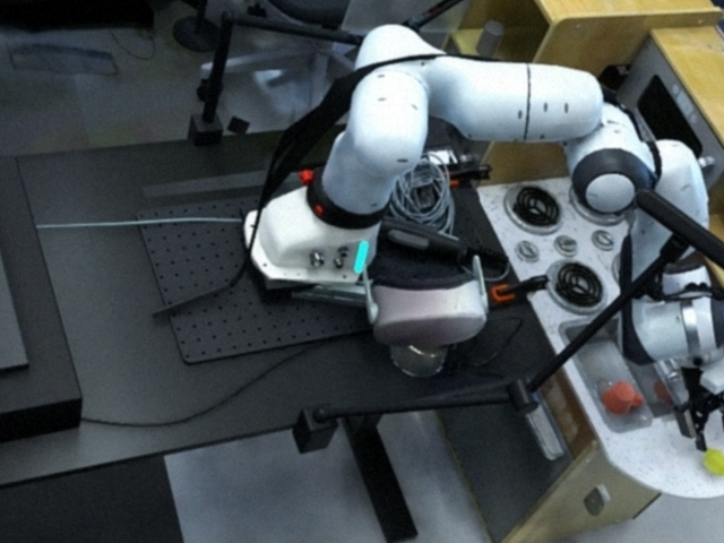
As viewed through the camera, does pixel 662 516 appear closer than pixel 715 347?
No

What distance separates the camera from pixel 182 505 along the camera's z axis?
2.313 m

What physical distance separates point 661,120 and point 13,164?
1.172 m

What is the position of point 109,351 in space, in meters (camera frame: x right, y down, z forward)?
(-0.386, 0.122, 1.687)

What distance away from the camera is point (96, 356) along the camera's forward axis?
167.6cm

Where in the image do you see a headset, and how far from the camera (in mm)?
(415, 302), 1694 mm

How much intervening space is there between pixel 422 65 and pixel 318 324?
1.538 feet

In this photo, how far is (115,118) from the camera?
291.1cm

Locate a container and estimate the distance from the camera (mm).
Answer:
(433, 358), 1765 mm

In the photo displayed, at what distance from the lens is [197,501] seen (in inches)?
91.58

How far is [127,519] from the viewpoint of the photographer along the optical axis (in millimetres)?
2263

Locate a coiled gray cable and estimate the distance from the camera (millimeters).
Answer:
[428, 167], 1999 millimeters

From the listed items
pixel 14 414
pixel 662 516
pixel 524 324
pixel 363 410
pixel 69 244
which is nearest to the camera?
pixel 14 414

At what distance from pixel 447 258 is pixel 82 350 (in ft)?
2.156

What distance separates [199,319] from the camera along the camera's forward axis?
1.748 m

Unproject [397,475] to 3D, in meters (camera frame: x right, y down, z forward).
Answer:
(0.081, 0.467, 2.488)

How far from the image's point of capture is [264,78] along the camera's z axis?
3.144 meters

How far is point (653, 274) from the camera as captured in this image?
1434 millimetres

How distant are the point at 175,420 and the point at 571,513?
1.053 m

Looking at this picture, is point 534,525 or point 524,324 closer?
point 524,324
